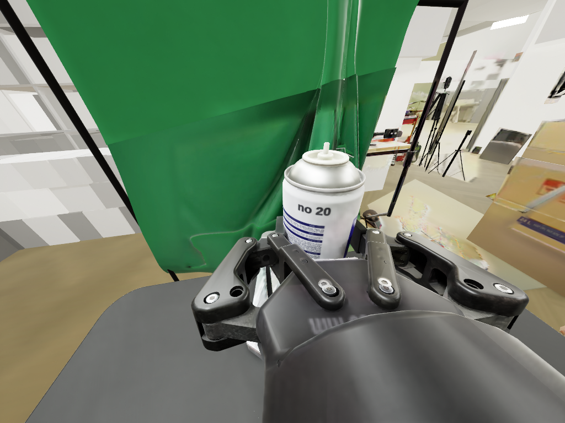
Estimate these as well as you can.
1. How far away from the viewer does the spot at column 534, row 316 sit (mm)?
252 millimeters
2. Please report the distance between the lens and the spot at column 304, row 280. (Unit: mm)
76 millimeters
3. How much more distant from the viewpoint is the spot at column 443, row 280 than the spot at column 463, row 281 (mm)?
26 millimeters
4. So how far away from us is the spot at column 381, row 260 in this picture (mm)?
84 millimeters
5. In terms of depth, which comes first from the camera: the spot at column 154, row 298 or the spot at column 249, row 297?
The spot at column 249, row 297
